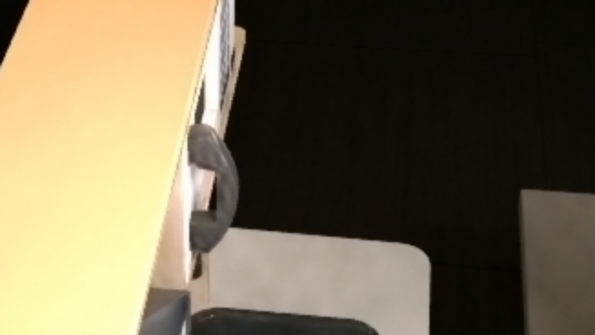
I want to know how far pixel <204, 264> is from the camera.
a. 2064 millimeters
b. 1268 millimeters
b

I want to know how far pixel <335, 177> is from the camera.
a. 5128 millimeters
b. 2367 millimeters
b

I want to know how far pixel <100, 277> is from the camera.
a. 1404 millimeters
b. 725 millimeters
b

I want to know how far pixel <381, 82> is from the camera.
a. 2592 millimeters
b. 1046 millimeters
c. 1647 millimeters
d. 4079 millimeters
a

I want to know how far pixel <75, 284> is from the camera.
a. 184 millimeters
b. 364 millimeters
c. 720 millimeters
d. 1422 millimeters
c

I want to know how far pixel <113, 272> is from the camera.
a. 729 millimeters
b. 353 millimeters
a

